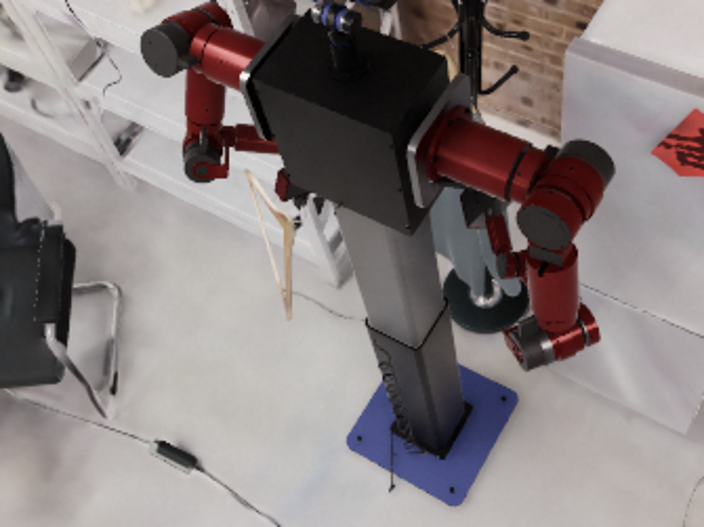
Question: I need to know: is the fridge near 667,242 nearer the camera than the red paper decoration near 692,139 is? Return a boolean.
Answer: False

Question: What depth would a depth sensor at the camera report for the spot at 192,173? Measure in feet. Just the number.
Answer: 6.6

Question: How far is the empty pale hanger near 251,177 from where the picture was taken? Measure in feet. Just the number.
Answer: 8.5

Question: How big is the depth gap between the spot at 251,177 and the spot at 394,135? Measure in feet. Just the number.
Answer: 3.6

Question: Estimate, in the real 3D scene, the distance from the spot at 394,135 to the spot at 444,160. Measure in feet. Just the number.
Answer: 0.4

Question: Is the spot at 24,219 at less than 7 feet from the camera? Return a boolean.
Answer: False

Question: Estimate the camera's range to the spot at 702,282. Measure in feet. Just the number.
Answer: 6.9

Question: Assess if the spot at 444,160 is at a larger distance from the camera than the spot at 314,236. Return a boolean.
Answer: False

